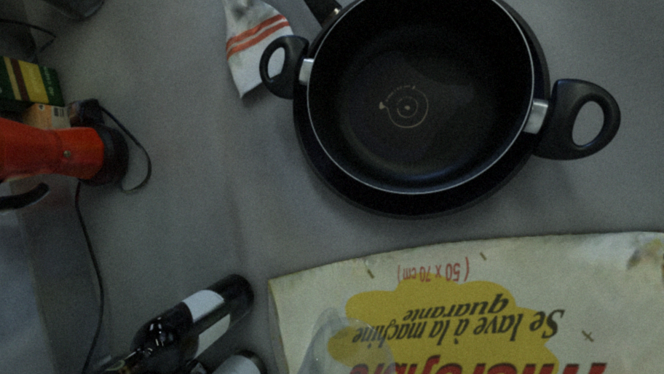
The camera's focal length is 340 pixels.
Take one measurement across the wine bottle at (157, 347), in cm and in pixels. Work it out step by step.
Real span: about 7.0 cm
Edge pixels: (140, 327), (177, 372)
Apparent span = sqrt((177 - 140)^2 + (372 - 327)^2) = 58 px
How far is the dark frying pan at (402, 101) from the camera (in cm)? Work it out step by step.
Real span: about 14.1 cm
Edge pixels: (364, 68), (437, 131)
Apparent span = sqrt((437 - 364)^2 + (131 - 68)^2) = 96 px
Distance from the camera = focal length * real span / apparent span = 340 * 14.1 / 96 = 49.9 cm
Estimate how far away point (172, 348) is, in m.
0.400
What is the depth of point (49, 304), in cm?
63.4
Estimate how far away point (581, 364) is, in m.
0.419
